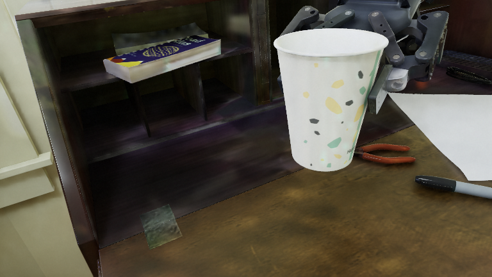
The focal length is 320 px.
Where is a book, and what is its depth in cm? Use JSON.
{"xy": [165, 54], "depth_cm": 55.5}
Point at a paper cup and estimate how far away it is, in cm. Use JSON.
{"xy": [310, 67], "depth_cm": 23.8}
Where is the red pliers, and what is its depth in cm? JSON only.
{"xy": [379, 146], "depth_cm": 53.4}
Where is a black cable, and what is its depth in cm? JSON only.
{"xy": [476, 77], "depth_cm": 73.7}
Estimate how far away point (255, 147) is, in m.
0.58
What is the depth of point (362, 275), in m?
0.35
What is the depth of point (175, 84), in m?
0.84
